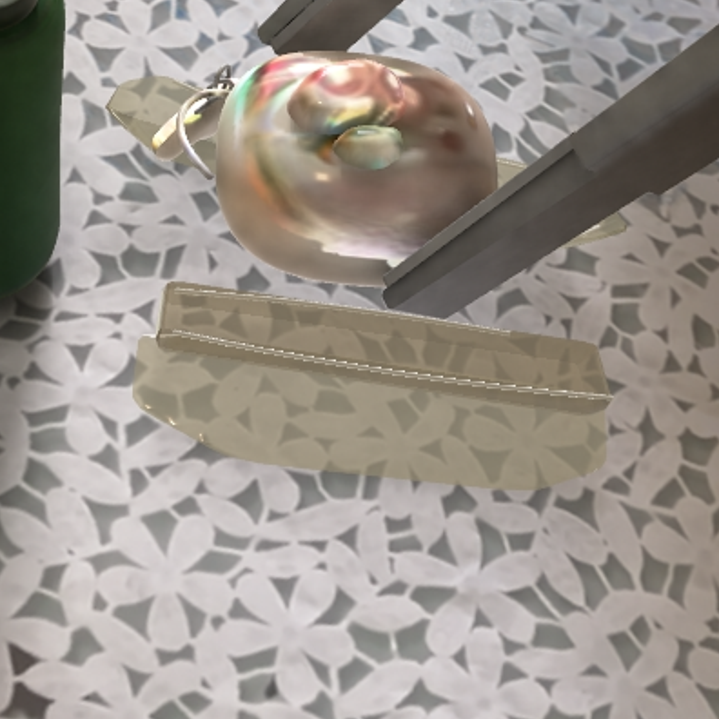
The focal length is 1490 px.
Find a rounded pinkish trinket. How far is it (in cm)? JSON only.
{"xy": [347, 140], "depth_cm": 29.2}
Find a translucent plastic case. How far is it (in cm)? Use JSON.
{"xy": [487, 396], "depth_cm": 40.4}
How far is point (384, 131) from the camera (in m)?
0.292
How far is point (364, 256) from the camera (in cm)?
29.3
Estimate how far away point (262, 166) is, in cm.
29.5
